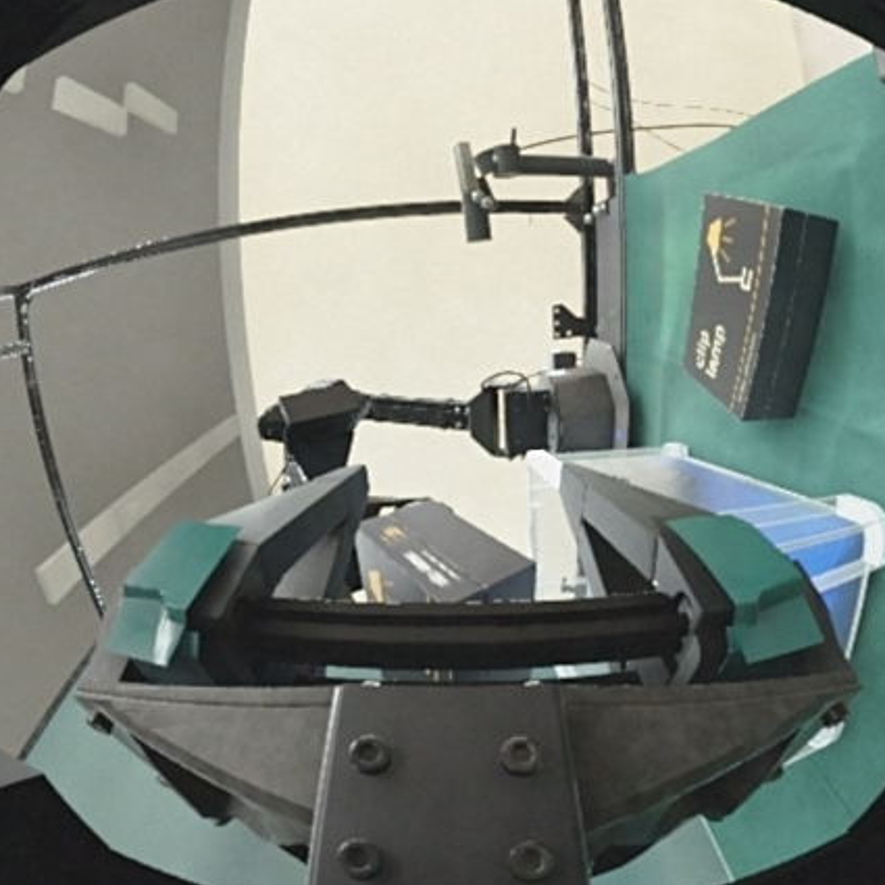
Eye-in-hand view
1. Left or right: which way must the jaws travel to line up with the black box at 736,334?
Right.
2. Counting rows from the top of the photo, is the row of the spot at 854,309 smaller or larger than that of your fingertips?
Smaller.
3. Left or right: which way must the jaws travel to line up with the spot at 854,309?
Right.
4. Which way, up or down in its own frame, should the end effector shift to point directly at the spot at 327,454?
Down.
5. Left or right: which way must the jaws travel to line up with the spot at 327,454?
Left.
